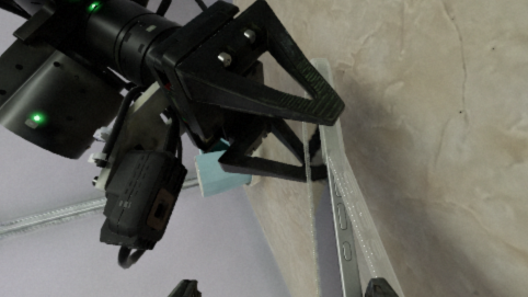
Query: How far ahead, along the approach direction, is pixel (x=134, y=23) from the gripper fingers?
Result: 14.2 centimetres
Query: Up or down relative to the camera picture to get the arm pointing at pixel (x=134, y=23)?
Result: Up
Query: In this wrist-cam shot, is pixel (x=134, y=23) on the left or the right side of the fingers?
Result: Left
